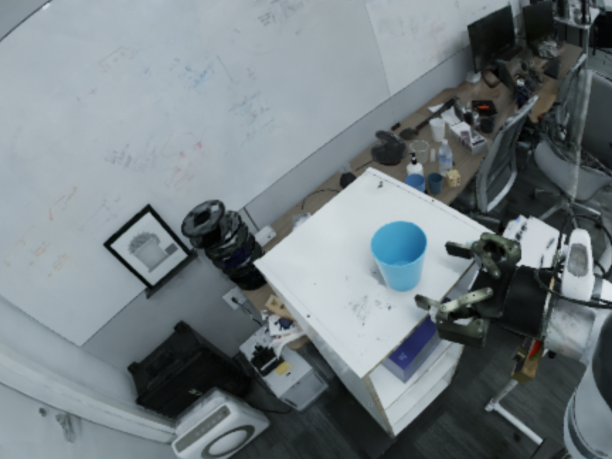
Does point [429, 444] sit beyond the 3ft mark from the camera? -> Yes.
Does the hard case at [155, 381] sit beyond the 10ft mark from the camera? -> No.
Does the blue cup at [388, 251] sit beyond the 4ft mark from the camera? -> No.
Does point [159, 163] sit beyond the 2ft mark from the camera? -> Yes.
